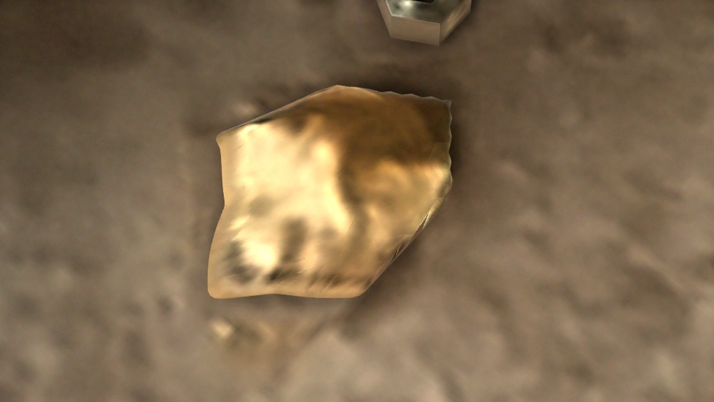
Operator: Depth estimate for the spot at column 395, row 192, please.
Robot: 11.3in
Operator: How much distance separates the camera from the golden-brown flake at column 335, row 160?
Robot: 11.5in
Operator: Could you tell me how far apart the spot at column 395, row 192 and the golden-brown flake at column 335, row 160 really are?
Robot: 0.6in
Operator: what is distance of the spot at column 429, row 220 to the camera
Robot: 11.5in
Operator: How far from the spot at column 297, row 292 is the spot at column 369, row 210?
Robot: 0.9in
